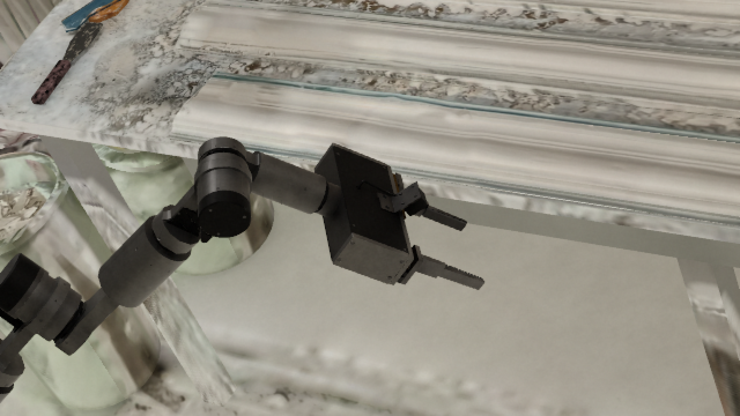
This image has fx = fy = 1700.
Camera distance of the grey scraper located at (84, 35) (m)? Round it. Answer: 2.9 m.
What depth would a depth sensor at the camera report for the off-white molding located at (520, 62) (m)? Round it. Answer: 2.5 m.
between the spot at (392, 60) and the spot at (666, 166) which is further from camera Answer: The spot at (392, 60).
